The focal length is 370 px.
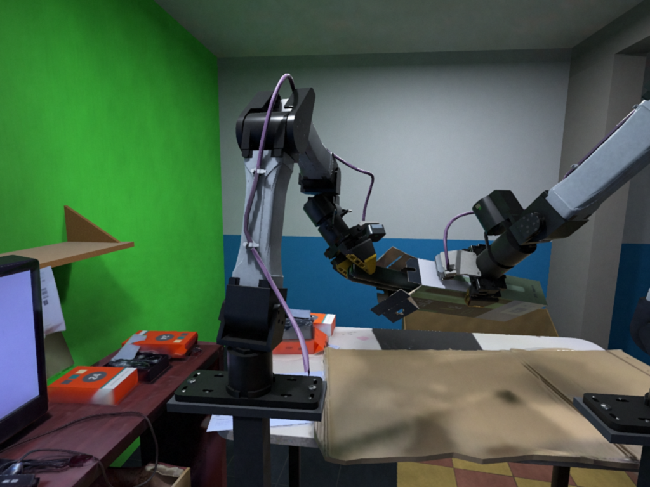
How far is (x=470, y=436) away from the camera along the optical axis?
0.714 meters

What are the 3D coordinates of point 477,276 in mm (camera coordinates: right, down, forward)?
(291, 63, 700)

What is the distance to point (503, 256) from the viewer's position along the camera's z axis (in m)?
0.647

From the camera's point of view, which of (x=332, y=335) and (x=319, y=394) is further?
(x=332, y=335)

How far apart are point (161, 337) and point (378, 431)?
0.754 meters

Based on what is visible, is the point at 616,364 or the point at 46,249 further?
the point at 46,249

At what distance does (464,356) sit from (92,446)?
0.937 metres

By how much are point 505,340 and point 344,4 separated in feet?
5.773

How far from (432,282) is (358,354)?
429 millimetres

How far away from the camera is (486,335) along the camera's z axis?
48.55 inches

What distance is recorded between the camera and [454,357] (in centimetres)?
104.9

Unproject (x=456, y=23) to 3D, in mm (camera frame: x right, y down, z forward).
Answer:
(747, -1253, 2083)

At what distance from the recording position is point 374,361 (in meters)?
1.018

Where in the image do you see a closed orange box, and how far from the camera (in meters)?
(79, 388), 0.887 meters

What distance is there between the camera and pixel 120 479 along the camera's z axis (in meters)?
0.924

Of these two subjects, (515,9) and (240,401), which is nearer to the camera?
(240,401)

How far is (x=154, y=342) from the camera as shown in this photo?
1117 mm

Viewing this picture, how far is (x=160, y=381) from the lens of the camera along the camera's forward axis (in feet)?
3.277
